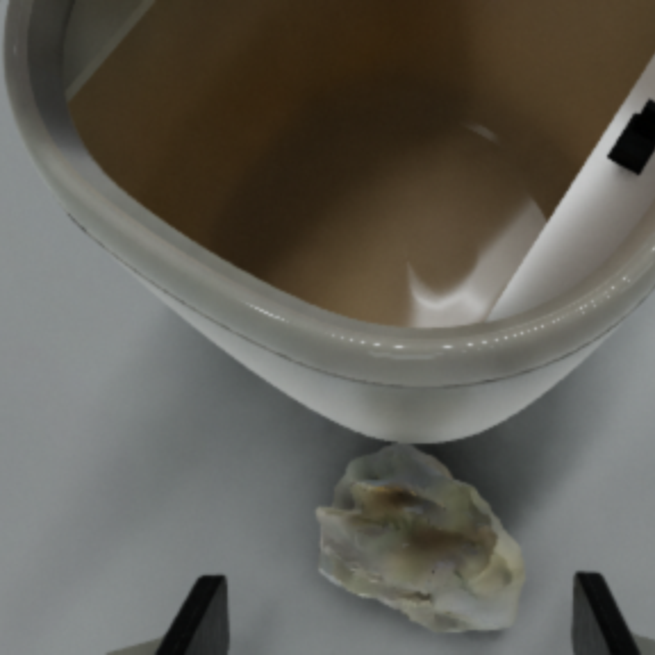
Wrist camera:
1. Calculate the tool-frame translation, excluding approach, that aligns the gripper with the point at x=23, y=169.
14.2 centimeters to the left / 11.2 centimeters up
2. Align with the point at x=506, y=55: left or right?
right
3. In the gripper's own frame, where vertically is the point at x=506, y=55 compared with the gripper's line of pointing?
14.7 centimeters up
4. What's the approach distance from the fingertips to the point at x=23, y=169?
9.8 centimeters
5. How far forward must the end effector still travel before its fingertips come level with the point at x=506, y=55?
6.7 centimeters
